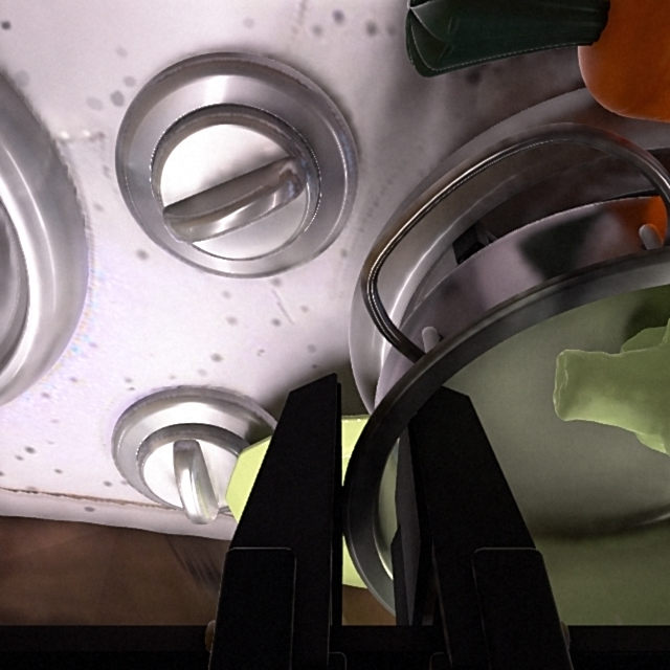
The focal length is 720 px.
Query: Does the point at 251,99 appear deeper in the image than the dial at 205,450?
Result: No
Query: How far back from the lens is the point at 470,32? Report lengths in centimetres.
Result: 11.2 cm
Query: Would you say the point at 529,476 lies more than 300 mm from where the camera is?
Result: No
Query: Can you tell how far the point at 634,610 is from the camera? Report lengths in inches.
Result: 5.6 in
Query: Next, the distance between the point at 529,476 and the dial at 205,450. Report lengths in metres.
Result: 0.092 m
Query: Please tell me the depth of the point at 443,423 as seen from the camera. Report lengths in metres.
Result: 0.104 m
